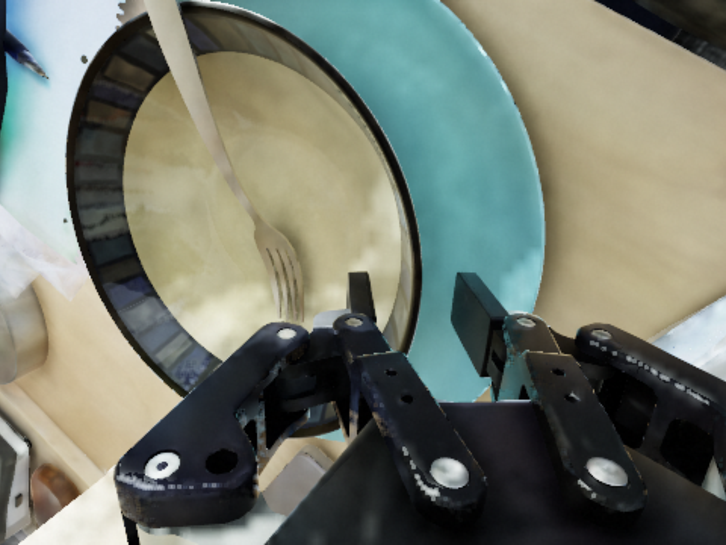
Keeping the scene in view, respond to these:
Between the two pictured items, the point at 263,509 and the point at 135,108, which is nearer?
the point at 263,509

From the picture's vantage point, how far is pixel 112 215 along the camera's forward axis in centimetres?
24.9

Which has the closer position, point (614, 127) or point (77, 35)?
point (614, 127)

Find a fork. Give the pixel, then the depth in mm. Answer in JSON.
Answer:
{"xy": [271, 239], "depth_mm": 238}

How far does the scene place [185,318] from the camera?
26.8cm

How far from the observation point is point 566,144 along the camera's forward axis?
0.190 m

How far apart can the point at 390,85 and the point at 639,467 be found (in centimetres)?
17.4

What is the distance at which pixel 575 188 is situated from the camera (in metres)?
0.194

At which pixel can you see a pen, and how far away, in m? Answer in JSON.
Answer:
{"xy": [14, 44], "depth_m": 0.278}

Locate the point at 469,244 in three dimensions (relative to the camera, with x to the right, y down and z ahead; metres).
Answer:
(0.050, -0.013, 0.214)

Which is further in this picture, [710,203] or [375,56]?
[375,56]

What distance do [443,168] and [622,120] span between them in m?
0.070

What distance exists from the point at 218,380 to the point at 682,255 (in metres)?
0.185

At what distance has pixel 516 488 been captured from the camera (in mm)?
78

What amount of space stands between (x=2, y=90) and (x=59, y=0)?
0.247ft

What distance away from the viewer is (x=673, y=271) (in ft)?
0.622

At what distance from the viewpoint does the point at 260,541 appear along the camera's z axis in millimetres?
73

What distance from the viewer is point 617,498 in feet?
0.229

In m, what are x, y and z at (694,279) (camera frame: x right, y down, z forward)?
(0.132, 0.003, 0.187)
